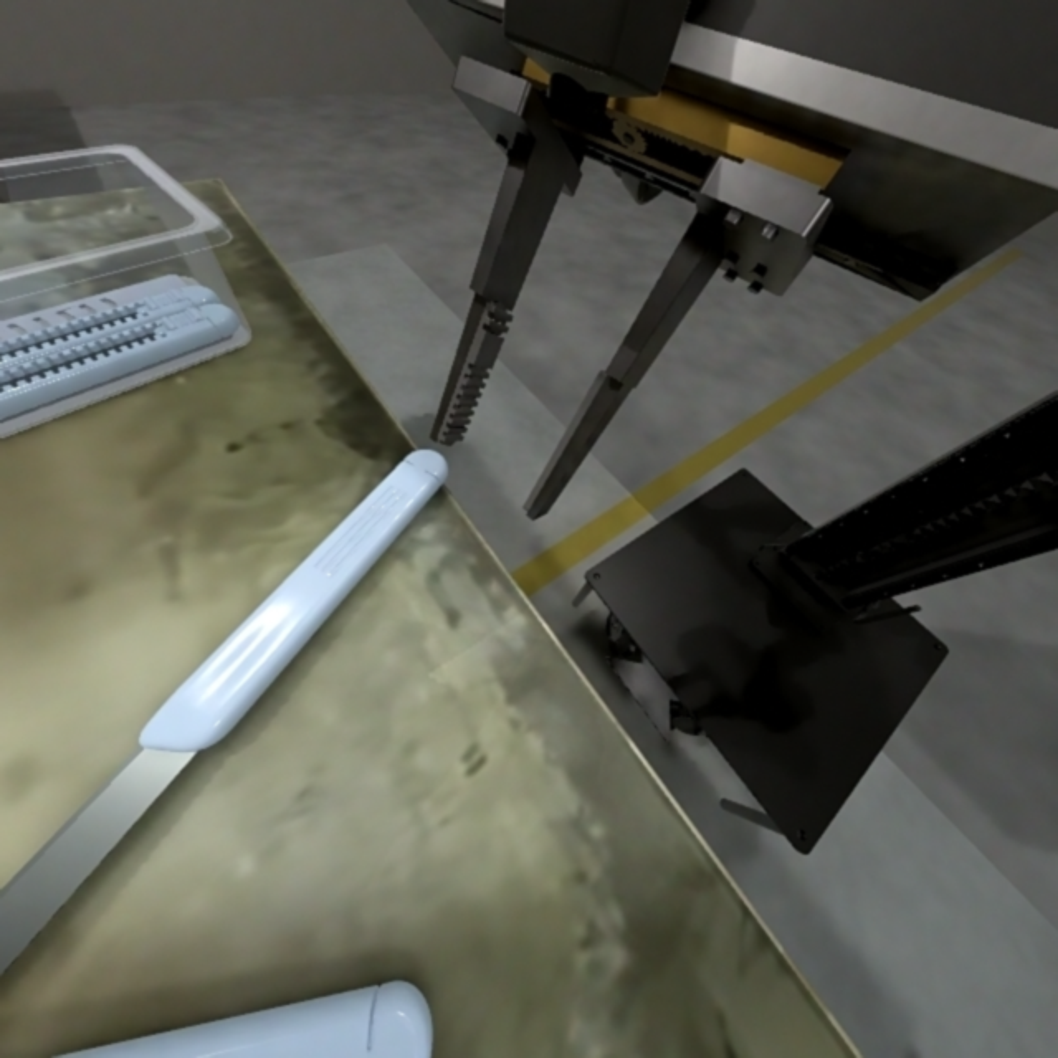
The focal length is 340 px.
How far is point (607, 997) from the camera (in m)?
0.105
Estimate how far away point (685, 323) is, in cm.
166.2
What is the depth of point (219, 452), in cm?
18.4
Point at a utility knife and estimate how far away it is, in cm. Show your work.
Location: (250, 663)
Edges: (185, 682), (232, 727)
Apparent span = √((232 - 185)² + (727 - 682)²) = 65 px
True span ≈ 2.3 cm
Distance from the camera = focal length · true span / apparent span = 340 · 2.3 / 65 = 12.0 cm
